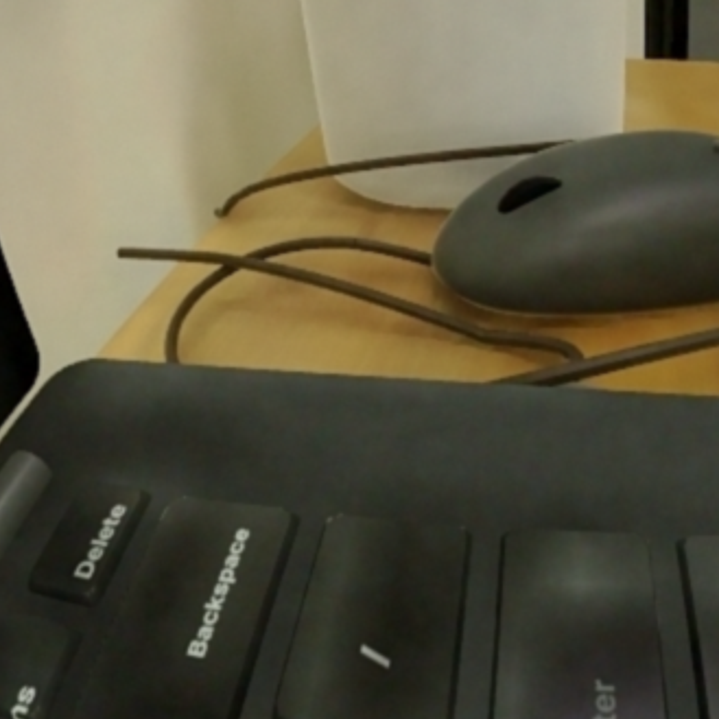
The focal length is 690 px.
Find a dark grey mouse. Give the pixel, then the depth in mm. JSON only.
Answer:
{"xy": [586, 258], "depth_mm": 135}

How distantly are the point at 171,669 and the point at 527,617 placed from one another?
0.112ft

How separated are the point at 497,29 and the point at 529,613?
15.1cm

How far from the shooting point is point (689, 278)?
5.32 inches

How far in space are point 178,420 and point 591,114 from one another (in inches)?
6.03

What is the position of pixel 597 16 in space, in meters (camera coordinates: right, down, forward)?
(0.064, -0.097, 0.168)

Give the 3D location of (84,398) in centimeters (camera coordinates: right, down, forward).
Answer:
(-4.1, 0.6, 9.6)

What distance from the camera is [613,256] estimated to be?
13.4 cm

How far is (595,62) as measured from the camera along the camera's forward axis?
17.6 centimetres

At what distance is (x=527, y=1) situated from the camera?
6.23 inches

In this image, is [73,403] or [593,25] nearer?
[73,403]

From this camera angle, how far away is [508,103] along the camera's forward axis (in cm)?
17.4

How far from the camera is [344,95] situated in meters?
0.193

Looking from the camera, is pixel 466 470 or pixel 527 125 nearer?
pixel 466 470

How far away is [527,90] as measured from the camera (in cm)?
17.3

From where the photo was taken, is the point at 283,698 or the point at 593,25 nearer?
the point at 283,698

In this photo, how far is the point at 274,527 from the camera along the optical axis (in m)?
0.072

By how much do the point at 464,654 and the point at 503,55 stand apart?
0.507ft
